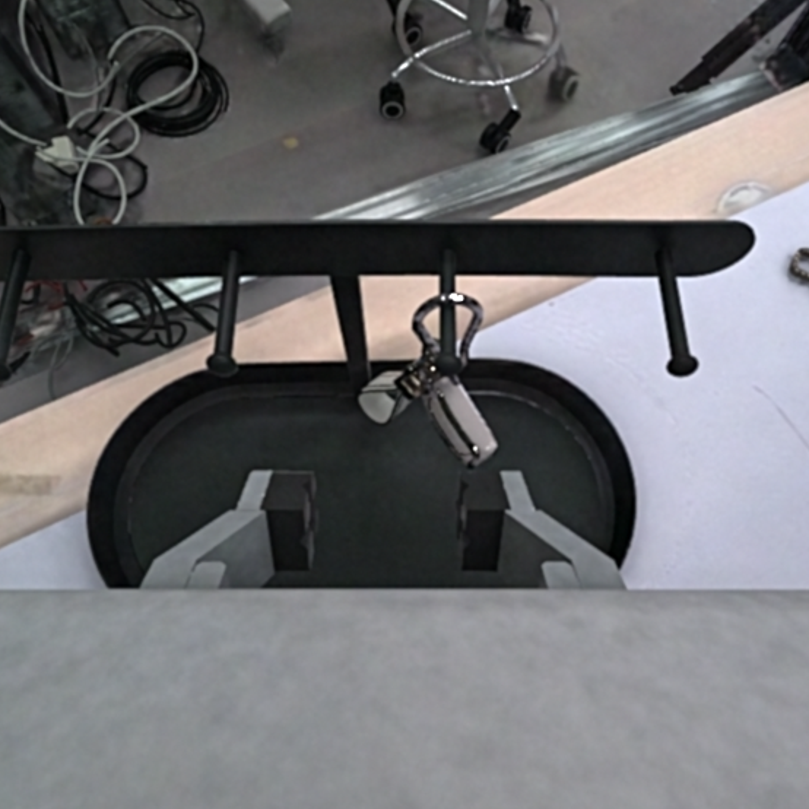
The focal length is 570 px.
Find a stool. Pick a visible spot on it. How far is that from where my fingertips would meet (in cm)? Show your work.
Where the fingertips would meet: pixel (386, 491), depth ≈ 14.2 cm
Stool: pixel (497, 137), depth ≈ 114.4 cm
Forward = object depth − fingertip depth = 114.4 − 14.2 = 100.2 cm
Right of the fingertips ≈ 20.9 cm
Down from the fingertips ≈ -61.3 cm
Distance = √(forward² + right² + down²) = √(100.2² + 20.9² + (-61.3)²) = 119.3 cm
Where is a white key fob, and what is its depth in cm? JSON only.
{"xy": [440, 403], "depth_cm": 21.8}
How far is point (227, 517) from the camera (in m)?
0.118
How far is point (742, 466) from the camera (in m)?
0.343
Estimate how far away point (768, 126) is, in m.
0.442
